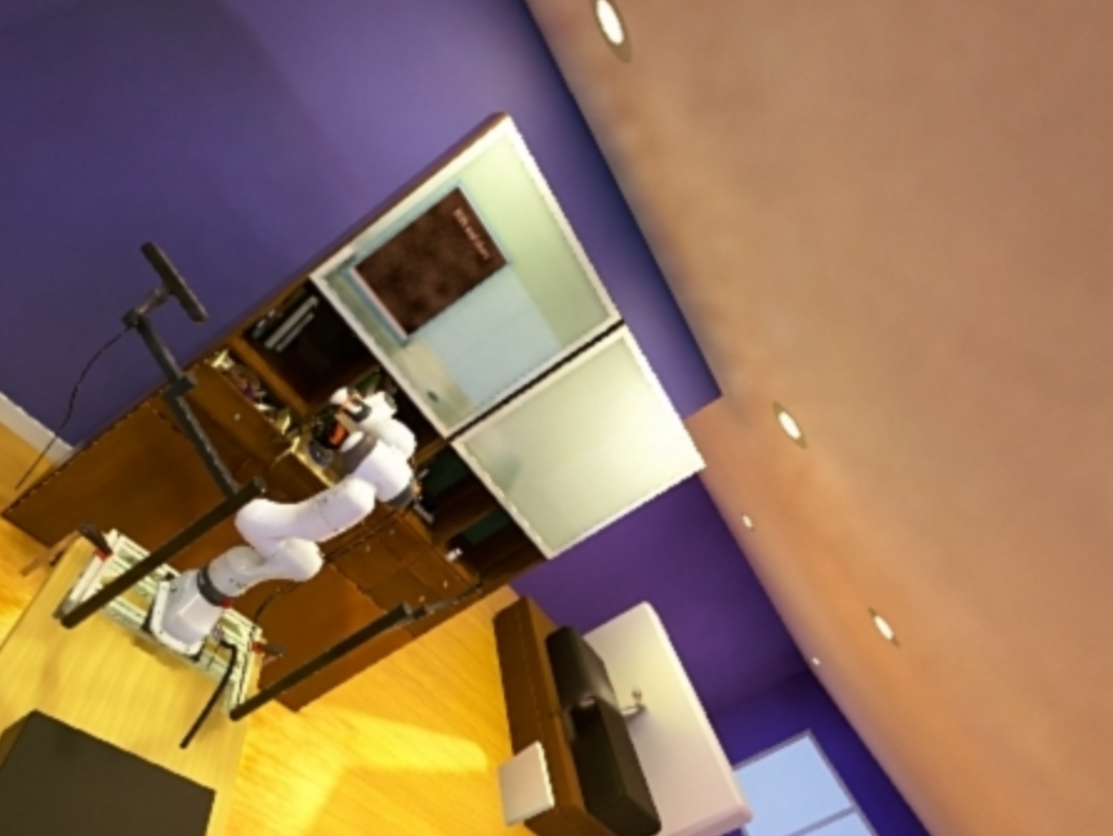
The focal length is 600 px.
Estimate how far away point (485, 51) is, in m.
1.924
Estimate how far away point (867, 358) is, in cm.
118.1
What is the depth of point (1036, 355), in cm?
75.1
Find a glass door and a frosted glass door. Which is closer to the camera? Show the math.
Glass door: pixel (557, 492), depth ≈ 236.3 cm
Frosted glass door: pixel (495, 250), depth ≈ 185.3 cm
Depths: 185.3 < 236.3
Closer: frosted glass door
